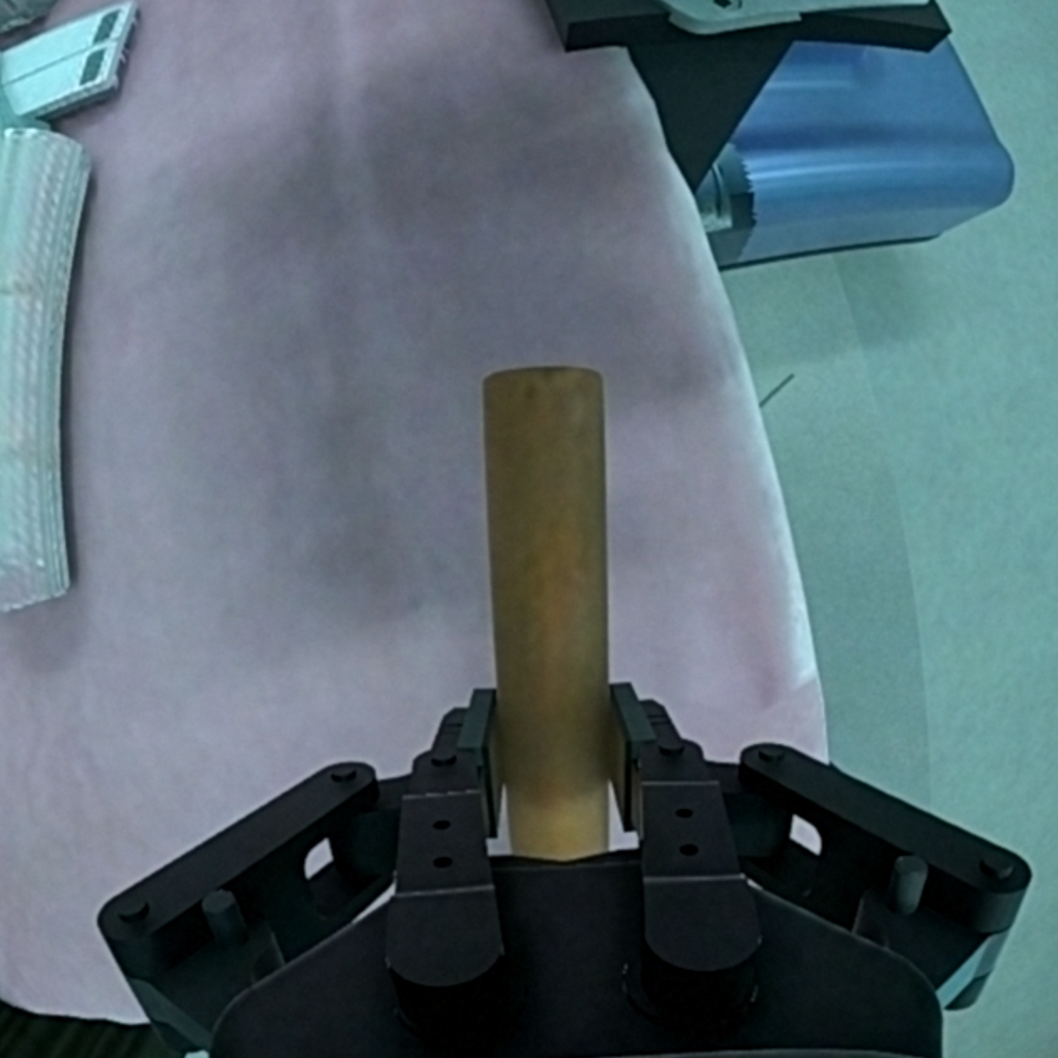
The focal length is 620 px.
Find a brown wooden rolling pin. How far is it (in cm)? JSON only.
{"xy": [539, 580], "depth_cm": 12.6}
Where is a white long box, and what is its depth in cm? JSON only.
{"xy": [94, 87], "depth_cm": 16.6}
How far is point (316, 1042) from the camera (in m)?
0.049
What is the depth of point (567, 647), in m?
0.130
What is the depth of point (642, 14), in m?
0.177
